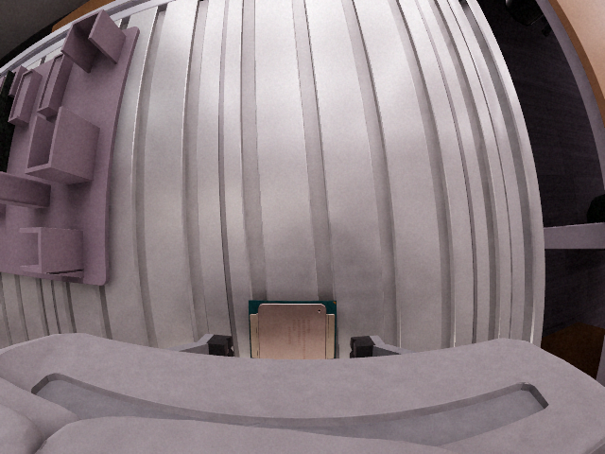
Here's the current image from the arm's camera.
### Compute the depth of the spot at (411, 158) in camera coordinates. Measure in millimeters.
169 mm

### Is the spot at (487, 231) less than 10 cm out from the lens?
no

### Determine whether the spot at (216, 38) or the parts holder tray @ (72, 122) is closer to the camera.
the parts holder tray @ (72, 122)

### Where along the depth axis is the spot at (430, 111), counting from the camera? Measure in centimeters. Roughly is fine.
17 cm

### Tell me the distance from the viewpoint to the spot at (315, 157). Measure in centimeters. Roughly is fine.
18 cm

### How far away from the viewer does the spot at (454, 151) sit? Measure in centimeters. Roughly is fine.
17 cm

